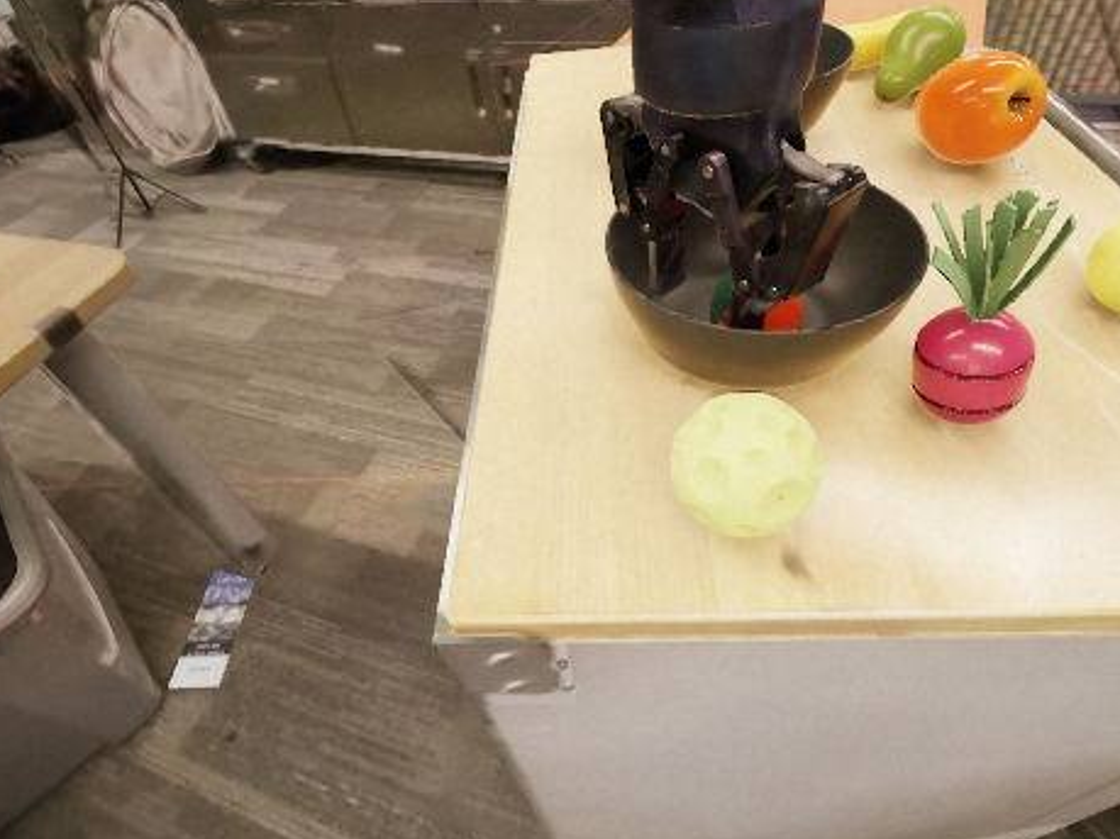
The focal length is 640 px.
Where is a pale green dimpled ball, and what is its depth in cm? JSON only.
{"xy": [725, 447], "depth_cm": 26.4}
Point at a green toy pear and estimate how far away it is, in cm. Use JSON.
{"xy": [935, 42], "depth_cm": 55.3}
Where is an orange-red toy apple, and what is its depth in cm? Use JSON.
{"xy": [965, 120], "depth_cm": 45.8}
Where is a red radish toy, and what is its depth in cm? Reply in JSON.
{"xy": [984, 398], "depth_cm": 30.5}
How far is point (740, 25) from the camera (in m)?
0.225
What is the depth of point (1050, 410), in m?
0.335
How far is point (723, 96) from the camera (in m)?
0.242
